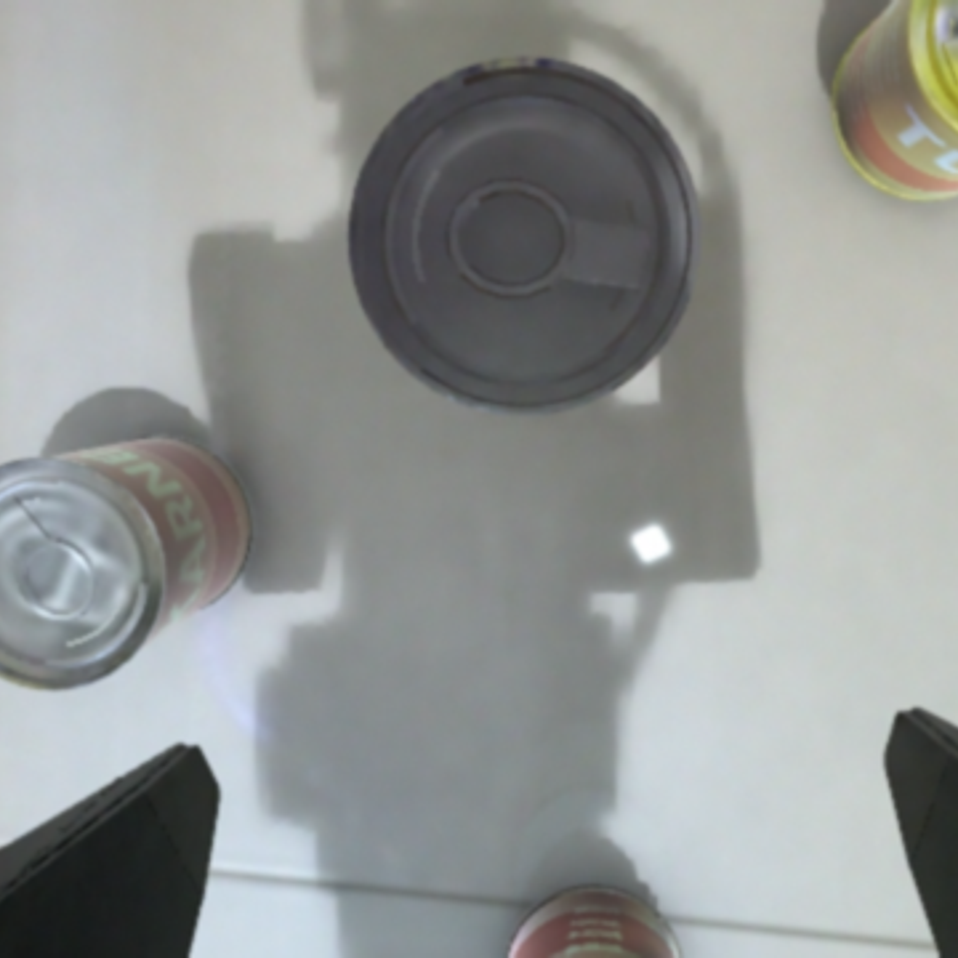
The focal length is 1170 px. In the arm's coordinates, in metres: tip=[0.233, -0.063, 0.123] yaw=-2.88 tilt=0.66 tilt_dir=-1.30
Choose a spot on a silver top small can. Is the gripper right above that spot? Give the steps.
Silver top small can: at (131, 546)
Spot straight below the gripper: (557, 509)
Offset right in the picture ~ -0.097 m
Offset up in the picture ~ 0.006 m, after correcting for the viewing angle (in raw pixels, the point is below the landing spot)
Picture right, in the arm's axes = (cos(yaw), sin(yaw)) = (cos(-2.88), sin(-2.88)) = (-0.966, -0.259)
Picture up, in the arm's axes = (-sin(yaw), cos(yaw)) = (0.259, -0.966)
Move = offset right * picture right + offset up * picture up = -0.097 * (-0.966, -0.259) + 0.006 * (0.259, -0.966) = (0.095, 0.019) m
New position = tip + move = (0.233, -0.063) + (0.095, 0.019) = (0.328, -0.044) m
Length of the move = sqrt(0.095**2 + 0.019**2) = 0.097 m
Lined up (within 0.02 m)? 0.097 >= 0.02, so no
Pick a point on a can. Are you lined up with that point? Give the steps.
Can: at (533, 307)
Spot straight below the gripper: (557, 509)
Offset right in the picture ~ 0.000 m
Offset up in the picture ~ 0.052 m
Picture right, in the arm's axes = (cos(yaw), sin(yaw)) = (cos(-2.88), sin(-2.88)) = (-0.966, -0.259)
Picture up, in the arm's axes = (-sin(yaw), cos(yaw)) = (0.259, -0.966)
Move = offset right * picture right + offset up * picture up = 0.000 * (-0.966, -0.259) + 0.052 * (0.259, -0.966) = (0.013, -0.050) m
New position = tip + move = (0.233, -0.063) + (0.013, -0.050) = (0.246, -0.113) m
Length of the move = sqrt(0.013**2 + (-0.050)**2) = 0.052 m
Lined up (within 0.02 m)? 0.052 >= 0.02, so no
